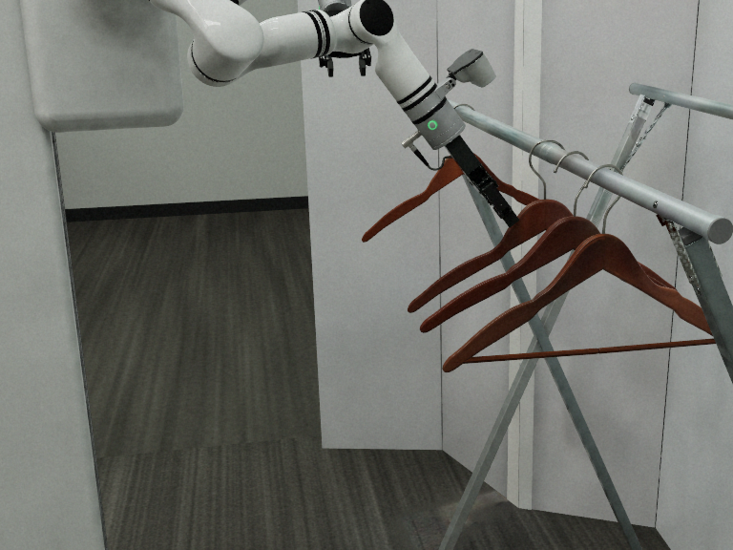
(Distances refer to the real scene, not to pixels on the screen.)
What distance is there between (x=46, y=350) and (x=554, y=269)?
1439 millimetres

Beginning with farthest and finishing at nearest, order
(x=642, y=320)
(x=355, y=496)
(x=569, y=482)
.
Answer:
(x=355, y=496), (x=569, y=482), (x=642, y=320)

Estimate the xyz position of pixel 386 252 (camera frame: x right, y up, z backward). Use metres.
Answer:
(0.061, 0.070, -2.815)

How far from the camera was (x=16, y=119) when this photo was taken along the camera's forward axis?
48.84 inches

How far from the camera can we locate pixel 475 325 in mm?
2681

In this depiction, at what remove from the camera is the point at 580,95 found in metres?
2.244

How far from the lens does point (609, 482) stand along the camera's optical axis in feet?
6.937

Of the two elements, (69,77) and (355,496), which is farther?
(355,496)

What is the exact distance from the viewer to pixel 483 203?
1910mm

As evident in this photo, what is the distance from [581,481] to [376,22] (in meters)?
1.754

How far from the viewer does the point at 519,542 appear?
2.465 metres

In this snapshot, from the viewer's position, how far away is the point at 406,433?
9.810 feet

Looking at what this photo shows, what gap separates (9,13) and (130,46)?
15.4 cm

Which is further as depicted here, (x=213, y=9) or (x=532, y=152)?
(x=532, y=152)

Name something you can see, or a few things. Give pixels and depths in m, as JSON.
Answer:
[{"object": "brown wooden hanger", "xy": [545, 208], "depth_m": 1.294}]

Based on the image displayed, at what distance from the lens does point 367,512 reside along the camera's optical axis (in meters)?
2.647

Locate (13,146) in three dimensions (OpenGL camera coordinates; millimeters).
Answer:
(-476, 173, -1248)

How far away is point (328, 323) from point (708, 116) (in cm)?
134.2
